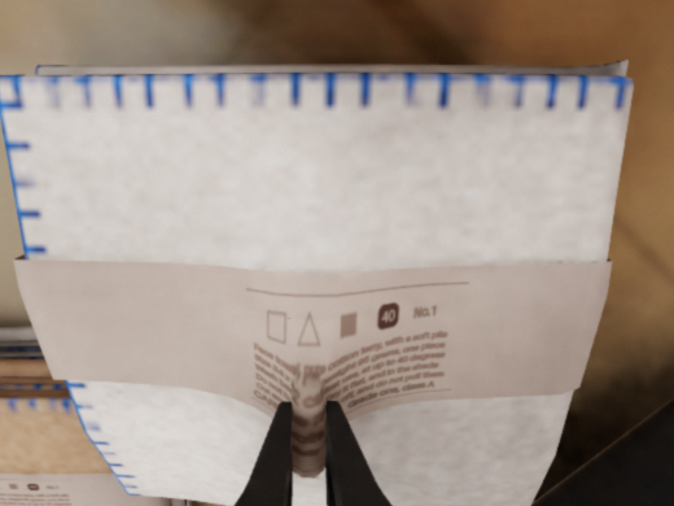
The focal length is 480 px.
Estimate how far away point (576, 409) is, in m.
0.298
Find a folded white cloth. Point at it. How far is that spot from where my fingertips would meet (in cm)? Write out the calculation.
Where the fingertips would meet: pixel (309, 414), depth ≈ 13.0 cm
Folded white cloth: pixel (153, 271), depth ≈ 13.5 cm
Ahead = object depth − fingertip depth = 13.5 − 13.0 = 0.5 cm
Right of the fingertips ≈ -4.4 cm
Down from the fingertips ≈ -3.9 cm
Straight-line distance = √(ahead² + right² + down²) = √(0.5² + (-4.4)² + (-3.9)²) = 5.9 cm
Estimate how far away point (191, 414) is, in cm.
16.3
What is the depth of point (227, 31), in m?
0.201
